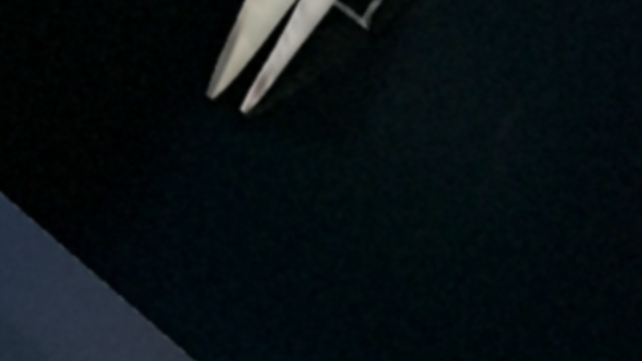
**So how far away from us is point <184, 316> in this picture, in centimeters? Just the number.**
46.4

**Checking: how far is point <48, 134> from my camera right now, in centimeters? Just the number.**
48.2

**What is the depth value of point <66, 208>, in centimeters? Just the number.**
47.6

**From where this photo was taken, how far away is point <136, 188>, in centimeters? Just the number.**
47.4

